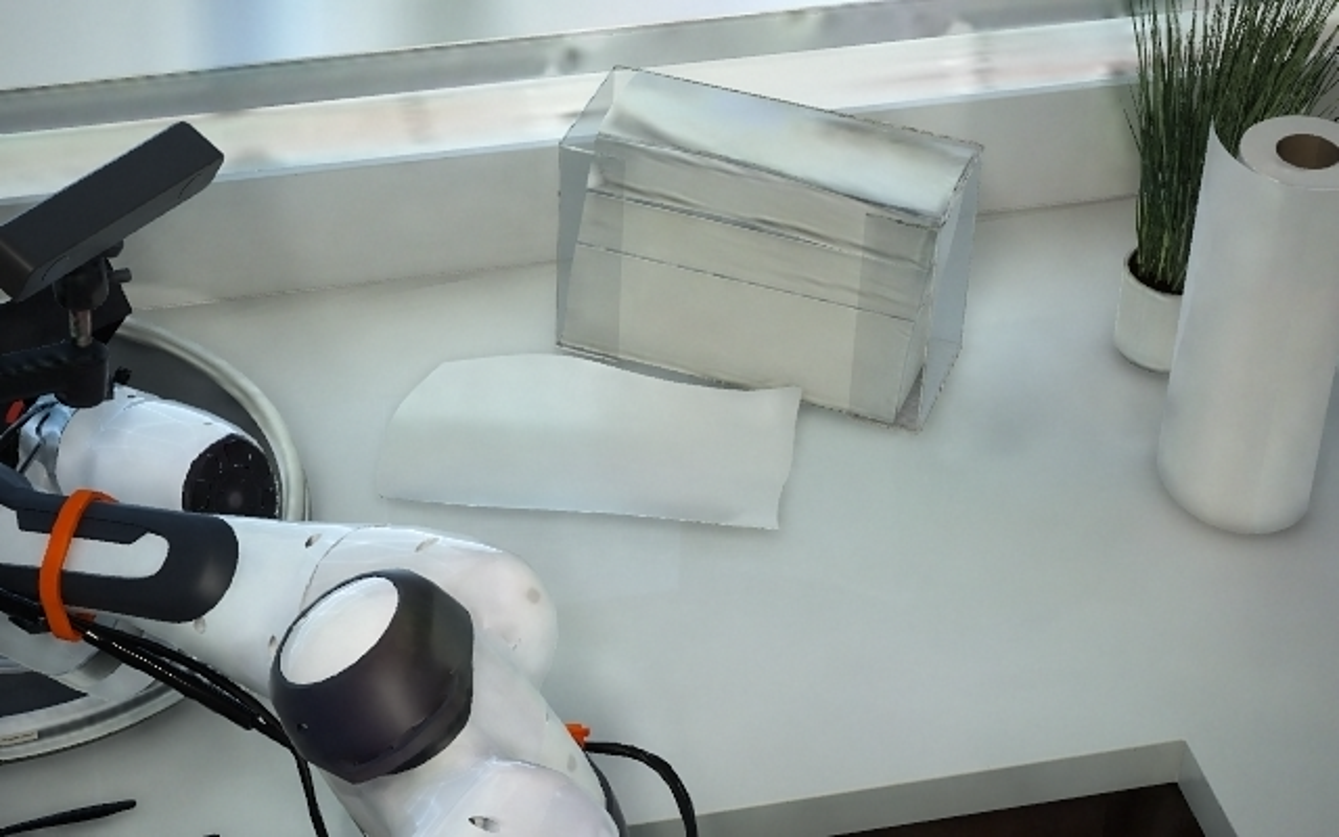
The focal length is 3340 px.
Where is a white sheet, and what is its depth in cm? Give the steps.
Position in the image: (540, 425)
Edge pixels: (391, 420), (792, 451)
Size in pixels = sqrt((792 - 391)^2 + (451 - 420)^2) = 402 px
Physical size ≈ 28.0 cm
Distance = focal length * physical size / size in pixels = 3340 * 28.0 / 402 = 232.6 cm
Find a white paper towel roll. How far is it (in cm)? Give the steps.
Position in the image: (1241, 473)
Edge pixels: (1227, 529), (1294, 115)
Size in pixels = sqrt((1294 - 1227)^2 + (529 - 115)^2) = 419 px
Physical size ≈ 29.3 cm
Distance = focal length * physical size / size in pixels = 3340 * 29.3 / 419 = 233.6 cm
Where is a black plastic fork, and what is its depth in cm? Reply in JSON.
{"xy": [91, 815], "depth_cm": 200.8}
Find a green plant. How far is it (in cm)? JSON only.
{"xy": [1189, 128], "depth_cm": 232.8}
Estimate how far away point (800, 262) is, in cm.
231.1
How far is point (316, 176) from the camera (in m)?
2.40
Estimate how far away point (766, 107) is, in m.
2.34
